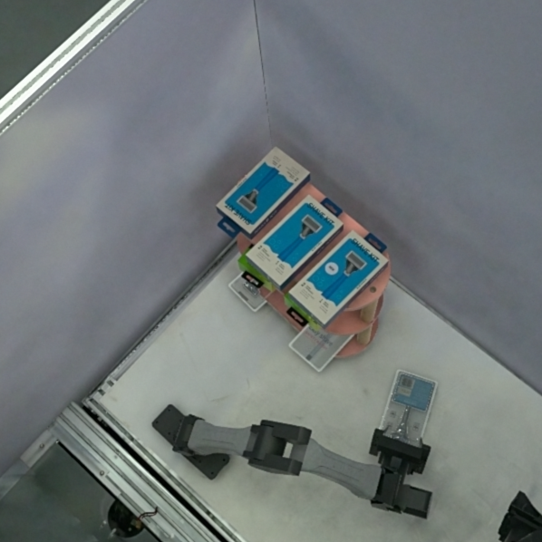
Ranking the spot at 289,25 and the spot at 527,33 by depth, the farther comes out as the spot at 289,25.
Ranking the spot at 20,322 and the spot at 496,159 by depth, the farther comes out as the spot at 20,322.
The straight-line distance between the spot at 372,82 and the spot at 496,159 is 25 centimetres.
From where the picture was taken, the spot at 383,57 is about 128 centimetres away.
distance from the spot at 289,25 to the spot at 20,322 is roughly 74 centimetres
